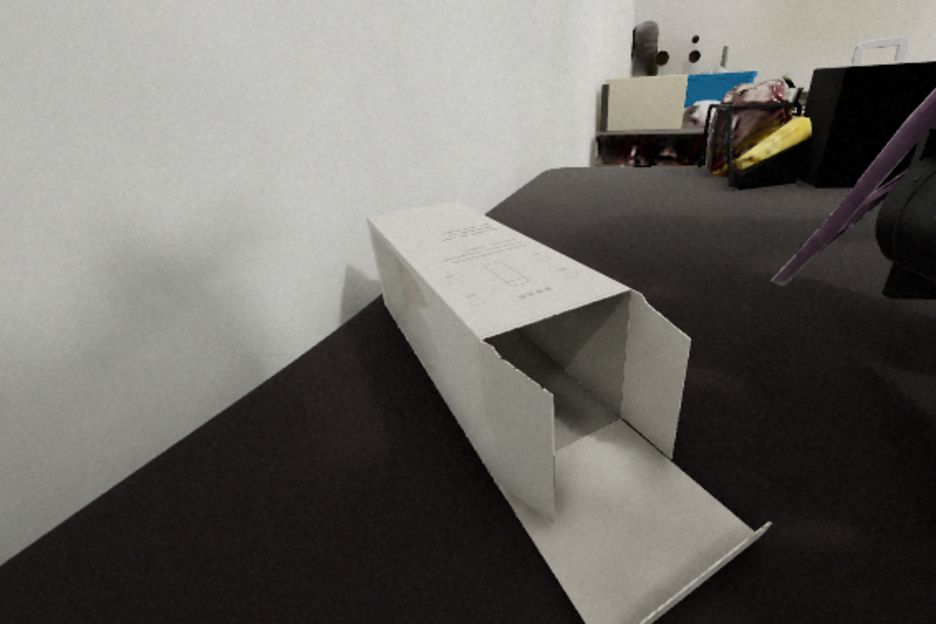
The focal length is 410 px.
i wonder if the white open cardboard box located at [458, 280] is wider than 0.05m Yes.
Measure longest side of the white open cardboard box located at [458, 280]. 0.214m.
